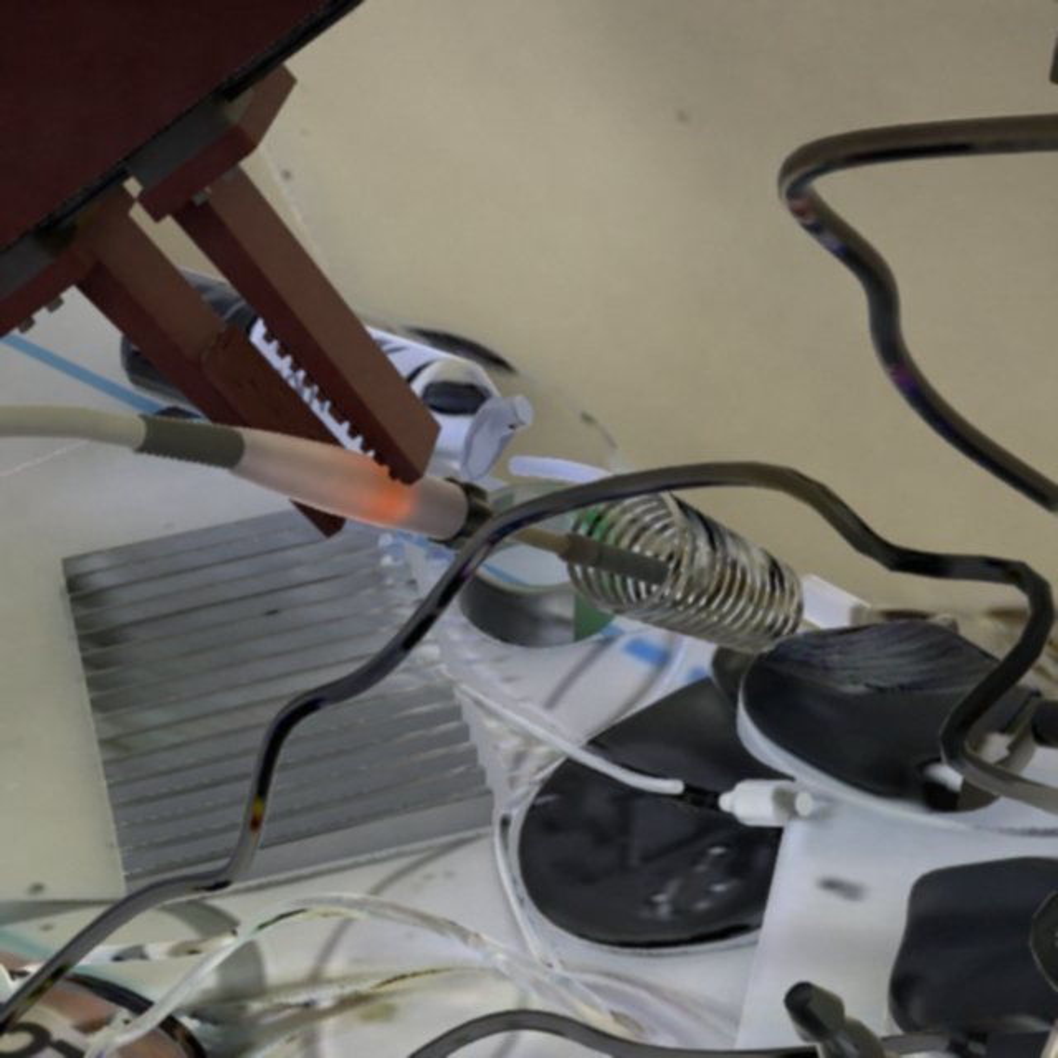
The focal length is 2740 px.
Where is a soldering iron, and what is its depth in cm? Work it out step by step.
Location: (343, 478)
Opposite edges: (353, 518), (372, 459)
Size in the image = √((372 - 353)² + (518 - 459)²) = 62 px
Actual size ≈ 1.3 cm
Distance = focal length · actual size / size in the image = 2740 · 1.3 / 62 = 57.5 cm
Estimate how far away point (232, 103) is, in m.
0.51
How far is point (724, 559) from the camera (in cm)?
64.3
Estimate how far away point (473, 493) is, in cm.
57.9
